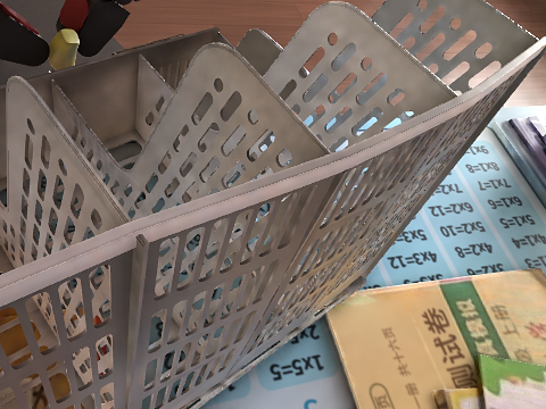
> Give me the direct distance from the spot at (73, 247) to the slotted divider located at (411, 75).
17.7 centimetres
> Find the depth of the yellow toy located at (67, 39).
42.2 centimetres
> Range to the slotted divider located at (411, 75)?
25.1 centimetres
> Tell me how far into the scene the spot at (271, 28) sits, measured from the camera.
197.4 centimetres
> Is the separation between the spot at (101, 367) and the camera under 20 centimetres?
No
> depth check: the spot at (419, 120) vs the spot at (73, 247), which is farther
The spot at (419, 120)
